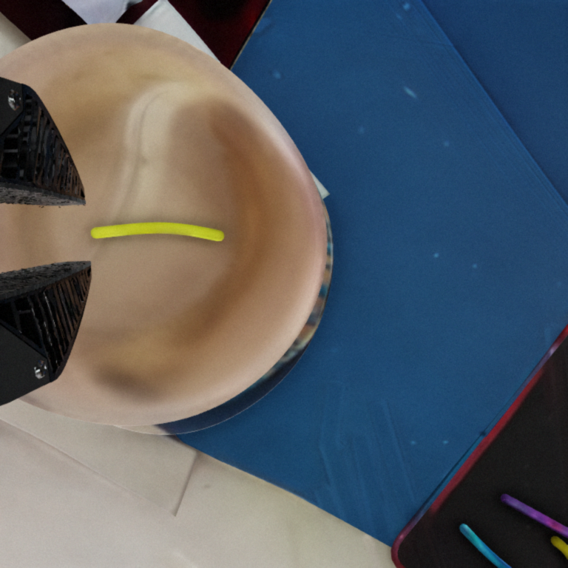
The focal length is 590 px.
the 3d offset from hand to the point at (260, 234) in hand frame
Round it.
Move the gripper 4 cm right, 1 cm down and 14 cm forward.
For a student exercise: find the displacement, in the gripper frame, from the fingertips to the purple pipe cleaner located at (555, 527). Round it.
23 cm right, 21 cm down and 21 cm forward, relative to the hand.
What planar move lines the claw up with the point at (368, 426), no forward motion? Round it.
Move the gripper 10 cm right and 14 cm down.
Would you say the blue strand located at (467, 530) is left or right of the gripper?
That's right.
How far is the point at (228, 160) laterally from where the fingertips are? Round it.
Roughly 2 cm right.
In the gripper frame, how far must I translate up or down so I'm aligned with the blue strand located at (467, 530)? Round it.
Approximately 21 cm down.
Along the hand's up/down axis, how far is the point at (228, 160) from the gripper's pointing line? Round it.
Approximately 4 cm up.
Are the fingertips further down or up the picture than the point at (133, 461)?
The fingertips are further up in the picture.
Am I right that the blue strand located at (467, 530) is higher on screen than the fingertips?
No.
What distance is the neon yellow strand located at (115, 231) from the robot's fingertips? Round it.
Looks like 13 cm.
